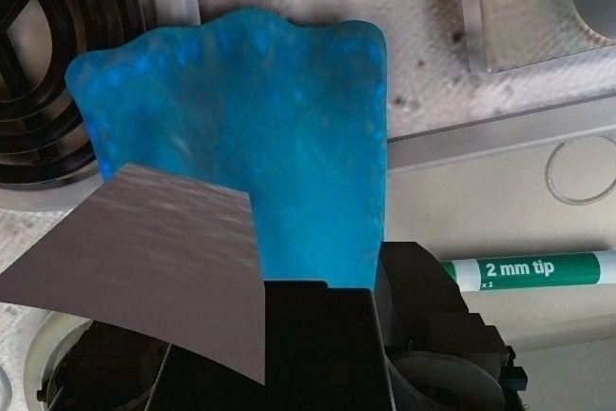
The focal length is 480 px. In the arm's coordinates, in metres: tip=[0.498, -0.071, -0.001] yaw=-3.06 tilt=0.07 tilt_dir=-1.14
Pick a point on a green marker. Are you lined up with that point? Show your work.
Green marker: pixel (523, 269)
Spot straight below the gripper: (299, 225)
Offset right in the image ≈ 0.115 m
Offset up in the image ≈ -0.056 m
Image right, in the arm's axes = (cos(yaw), sin(yaw)) = (cos(-3.06), sin(-3.06)) = (-0.997, -0.082)
Image up, in the arm's axes = (-sin(yaw), cos(yaw)) = (0.082, -0.997)
Move = offset right * image right + offset up * image up = 0.115 * (-0.997, -0.082) + (-0.056) * (0.082, -0.997) = (-0.119, 0.046) m
Goal = tip + move = (0.498, -0.071) + (-0.119, 0.046) = (0.379, -0.025) m
Length of the move = sqrt((-0.119)^2 + 0.046^2) = 0.128 m
Lined up (within 0.02 m)? 0.128 >= 0.02, so no
